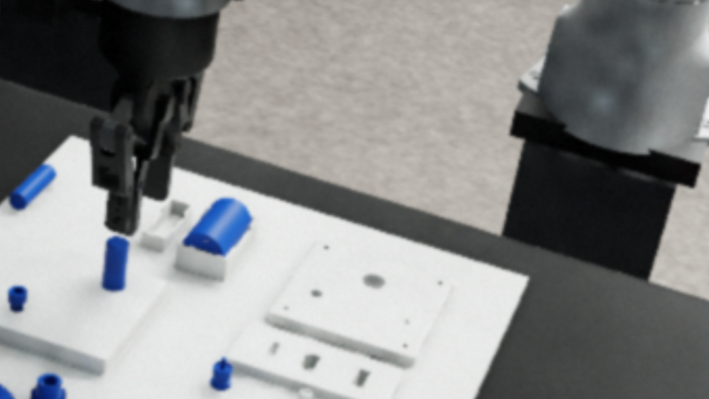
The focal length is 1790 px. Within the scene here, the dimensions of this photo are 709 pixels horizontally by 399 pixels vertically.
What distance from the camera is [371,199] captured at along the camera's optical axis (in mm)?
1454

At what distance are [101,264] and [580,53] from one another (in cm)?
49.4

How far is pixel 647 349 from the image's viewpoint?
1332mm

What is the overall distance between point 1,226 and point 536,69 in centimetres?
54.7

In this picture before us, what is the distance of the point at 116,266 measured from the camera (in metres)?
1.25

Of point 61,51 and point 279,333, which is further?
point 61,51

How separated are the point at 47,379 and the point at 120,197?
132 millimetres

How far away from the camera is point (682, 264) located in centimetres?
299.3

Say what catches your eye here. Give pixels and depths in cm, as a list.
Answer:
- large blue cylinder (218,230): 130.8 cm

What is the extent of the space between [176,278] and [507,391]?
252mm

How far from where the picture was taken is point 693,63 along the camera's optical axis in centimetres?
153.9

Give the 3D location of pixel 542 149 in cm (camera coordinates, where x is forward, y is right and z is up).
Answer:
(157.6, 16.6, 4.4)

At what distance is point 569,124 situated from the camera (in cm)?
156.6

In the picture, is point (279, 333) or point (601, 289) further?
point (601, 289)

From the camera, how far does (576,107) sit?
1.56m

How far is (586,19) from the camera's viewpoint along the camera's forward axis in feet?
5.07

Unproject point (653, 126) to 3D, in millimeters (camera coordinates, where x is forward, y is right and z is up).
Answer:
(1549, 260, 64)

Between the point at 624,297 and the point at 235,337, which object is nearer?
the point at 235,337
